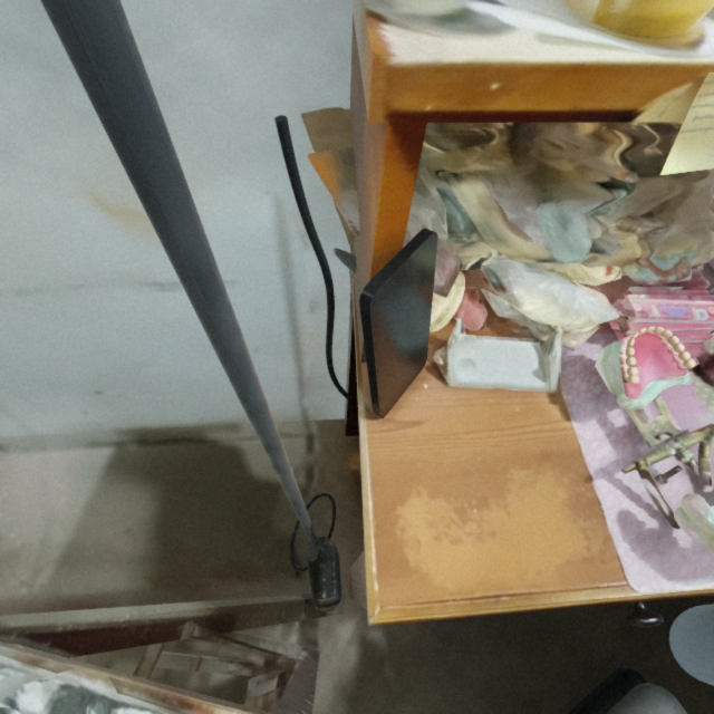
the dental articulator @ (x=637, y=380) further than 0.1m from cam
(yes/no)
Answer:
Yes.
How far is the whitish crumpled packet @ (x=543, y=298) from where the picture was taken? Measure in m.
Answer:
0.389
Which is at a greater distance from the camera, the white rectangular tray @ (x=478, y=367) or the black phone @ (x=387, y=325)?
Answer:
white rectangular tray
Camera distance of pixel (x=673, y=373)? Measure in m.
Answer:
0.349
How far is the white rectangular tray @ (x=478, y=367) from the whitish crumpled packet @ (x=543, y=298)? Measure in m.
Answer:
0.087
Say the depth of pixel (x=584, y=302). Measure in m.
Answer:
0.388
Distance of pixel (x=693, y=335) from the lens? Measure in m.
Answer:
0.402
